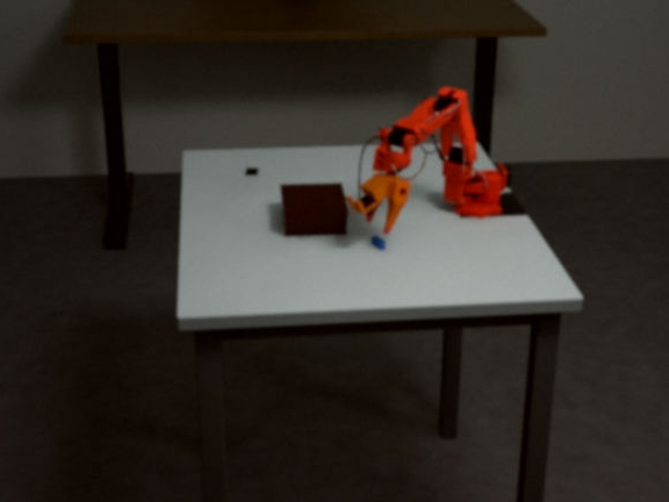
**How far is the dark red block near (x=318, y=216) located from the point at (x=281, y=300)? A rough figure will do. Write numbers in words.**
One foot.

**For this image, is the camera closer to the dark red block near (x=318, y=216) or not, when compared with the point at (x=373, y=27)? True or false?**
True.

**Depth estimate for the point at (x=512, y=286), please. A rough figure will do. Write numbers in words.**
Six feet.

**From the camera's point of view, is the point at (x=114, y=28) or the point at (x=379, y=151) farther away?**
The point at (x=114, y=28).

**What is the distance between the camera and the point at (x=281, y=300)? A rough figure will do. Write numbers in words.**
Six feet.

